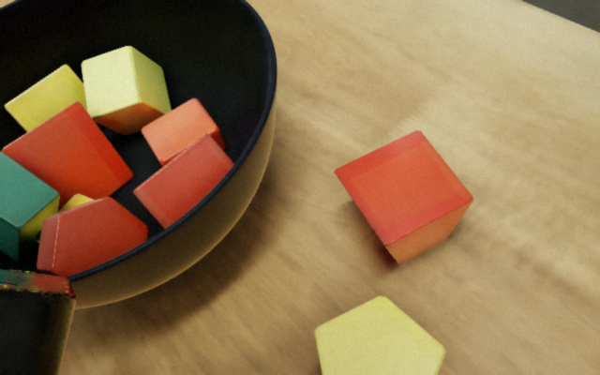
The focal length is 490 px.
Question: Which is closer: the red cube located at column 435, row 200, the pale yellow block located at column 127, row 87? Tell me briefly.
Answer: The red cube, it seems.

Question: Estimate the distance from the camera to the spot at pixel column 10, row 146. In inches, please. Tell me briefly.
Answer: About 8.4 inches.

Question: Along the viewing direction, how far away is the spot at pixel column 547, row 84 in inches? Tell me briefly.
Answer: That's 10.0 inches.

Question: Which is farther from the spot the photo was taken from, the spot at pixel column 432, row 189 or the spot at pixel column 472, row 134? Tell me briefly.
Answer: That would be the spot at pixel column 472, row 134.

Question: Work out how far the spot at pixel column 366, row 96 is from the camera's viewpoint. In inches, please. Tell me briefly.
Answer: Close to 10.5 inches.

Question: What is the Euclidean distance between the spot at pixel column 432, row 189 and the spot at pixel column 366, row 96 in inches? Tell me briefly.
Answer: I'd say 3.6 inches.

Question: Find the distance between the spot at pixel column 547, row 356 and the camera. In inches, please. Tell me briefly.
Answer: The depth is 7.2 inches.

Question: depth of the spot at pixel column 56, row 22
In inches, please. Tell me briefly.
Answer: Depth: 10.1 inches.

